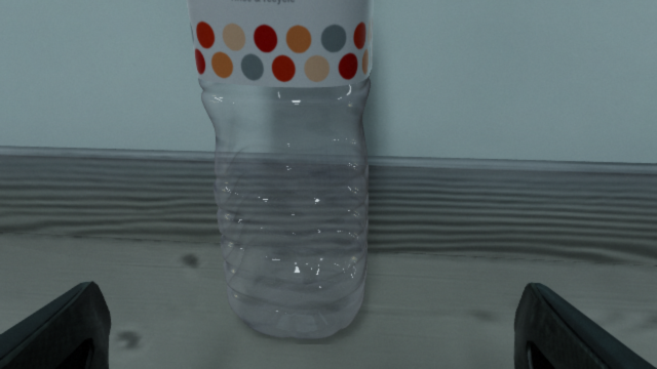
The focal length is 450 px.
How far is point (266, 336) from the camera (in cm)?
19.4
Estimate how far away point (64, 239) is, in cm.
27.5
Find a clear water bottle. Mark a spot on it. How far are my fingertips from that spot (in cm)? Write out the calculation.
Where the fingertips would meet: at (308, 305), depth ≈ 10.3 cm
Clear water bottle: at (288, 122), depth ≈ 14.7 cm
Ahead = object depth - fingertip depth = 14.7 - 10.3 = 4.4 cm
Right of the fingertips ≈ -0.8 cm
Down from the fingertips ≈ -4.8 cm
Distance = sqrt(ahead^2 + right^2 + down^2) = sqrt(4.4^2 + (-0.8)^2 + (-4.8)^2) = 6.6 cm
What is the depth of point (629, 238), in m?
0.234
